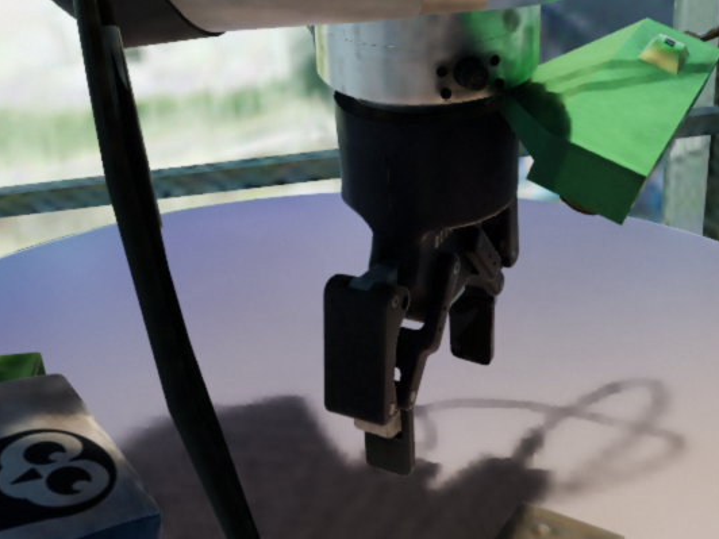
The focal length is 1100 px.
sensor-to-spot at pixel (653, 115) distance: 38.8cm
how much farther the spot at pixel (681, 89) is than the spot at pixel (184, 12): 11.7cm
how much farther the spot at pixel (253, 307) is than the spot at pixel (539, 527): 31.6cm
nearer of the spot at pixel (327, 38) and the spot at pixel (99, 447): the spot at pixel (99, 447)
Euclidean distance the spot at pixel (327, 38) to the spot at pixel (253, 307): 47.0cm
